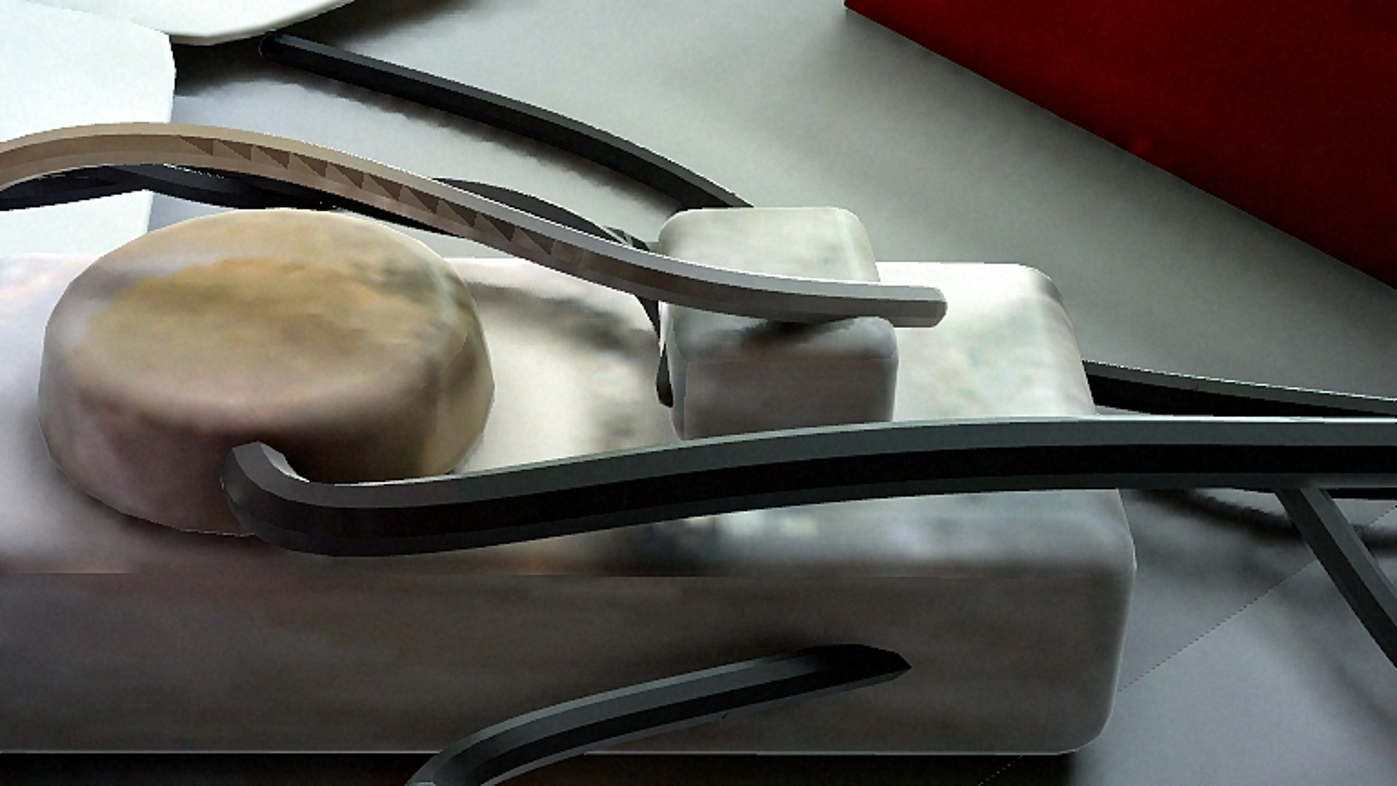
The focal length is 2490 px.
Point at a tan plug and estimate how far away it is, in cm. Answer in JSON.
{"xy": [255, 321], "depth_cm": 23.5}
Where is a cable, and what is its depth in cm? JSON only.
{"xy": [875, 302], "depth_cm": 23.6}
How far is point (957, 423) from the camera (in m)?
0.211
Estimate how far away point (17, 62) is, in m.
0.349
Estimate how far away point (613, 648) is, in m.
0.234
